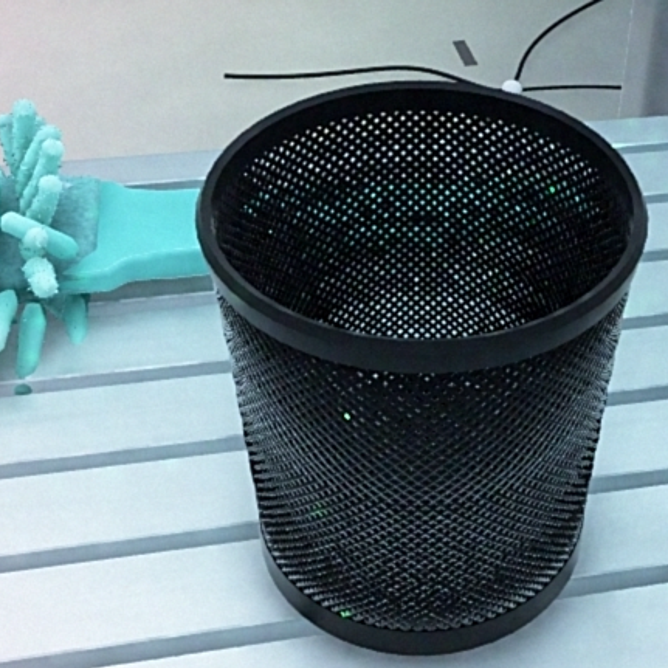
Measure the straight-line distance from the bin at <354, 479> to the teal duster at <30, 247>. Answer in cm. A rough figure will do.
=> 15
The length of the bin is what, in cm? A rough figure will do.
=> 12
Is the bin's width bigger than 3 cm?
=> yes
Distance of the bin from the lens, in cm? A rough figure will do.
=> 23
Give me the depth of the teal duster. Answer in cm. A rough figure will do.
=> 33
